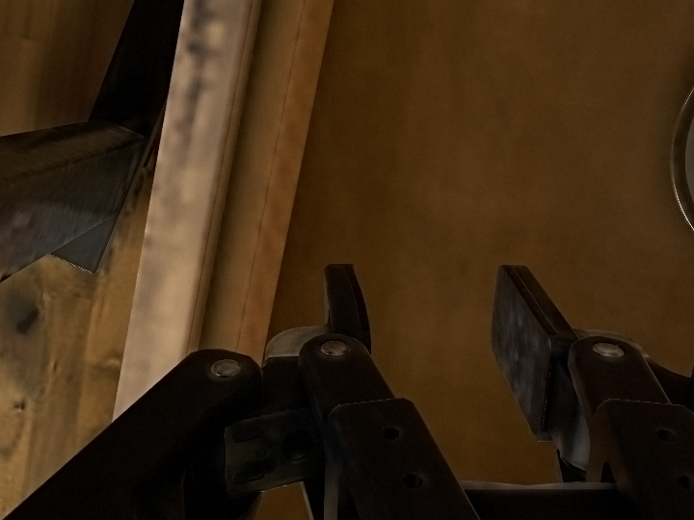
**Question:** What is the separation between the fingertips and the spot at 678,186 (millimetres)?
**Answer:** about 283 millimeters

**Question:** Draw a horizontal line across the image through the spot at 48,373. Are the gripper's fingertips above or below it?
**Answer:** above

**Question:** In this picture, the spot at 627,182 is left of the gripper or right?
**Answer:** right

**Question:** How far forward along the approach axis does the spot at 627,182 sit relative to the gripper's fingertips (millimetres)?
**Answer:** about 266 millimeters

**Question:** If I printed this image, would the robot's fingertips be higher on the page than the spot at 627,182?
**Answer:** no

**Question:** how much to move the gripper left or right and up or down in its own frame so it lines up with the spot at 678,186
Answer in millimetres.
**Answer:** right by 177 millimeters, down by 38 millimeters

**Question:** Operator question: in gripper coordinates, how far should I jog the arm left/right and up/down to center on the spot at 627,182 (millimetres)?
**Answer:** right by 173 millimeters, down by 50 millimeters

